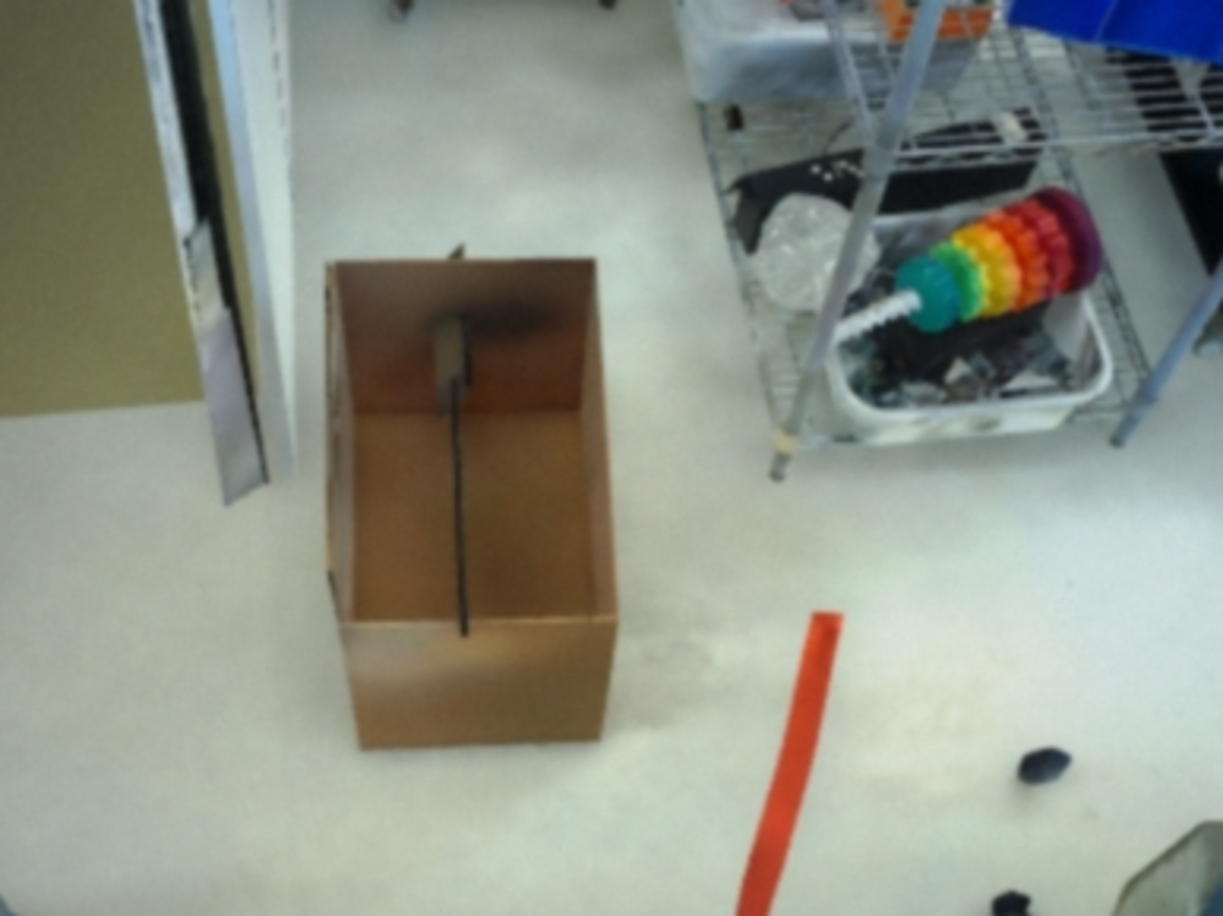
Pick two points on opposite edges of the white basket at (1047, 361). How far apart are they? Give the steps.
Actual span ≈ 37.5 cm
Edge pixels: (831, 394), (1108, 353)
Span in pixels = √((1108 − 831)² + (394 − 353)²) = 280 px
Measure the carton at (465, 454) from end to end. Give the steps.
Actual span ≈ 61.6 cm
Edge pixels: (455, 249), (480, 745)
Span in pixels = √((480 − 455)² + (745 − 249)²) = 497 px
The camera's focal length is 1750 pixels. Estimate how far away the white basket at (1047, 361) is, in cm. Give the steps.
Distance = focal length × actual span ÷ span in pixels = 1750 × 37.5 ÷ 280 = 234.4 cm
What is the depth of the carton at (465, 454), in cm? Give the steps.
Distance = focal length × actual span ÷ span in pixels = 1750 × 61.6 ÷ 497 = 216.9 cm
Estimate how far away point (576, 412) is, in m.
2.288
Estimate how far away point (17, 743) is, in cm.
215.9
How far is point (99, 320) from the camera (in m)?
2.498
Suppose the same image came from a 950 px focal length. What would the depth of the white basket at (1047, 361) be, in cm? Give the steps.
Distance = focal length × actual span ÷ span in pixels = 950 × 37.5 ÷ 280 = 127.2 cm
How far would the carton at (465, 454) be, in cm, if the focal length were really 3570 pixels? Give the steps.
Distance = focal length × actual span ÷ span in pixels = 3570 × 61.6 ÷ 497 = 442.5 cm
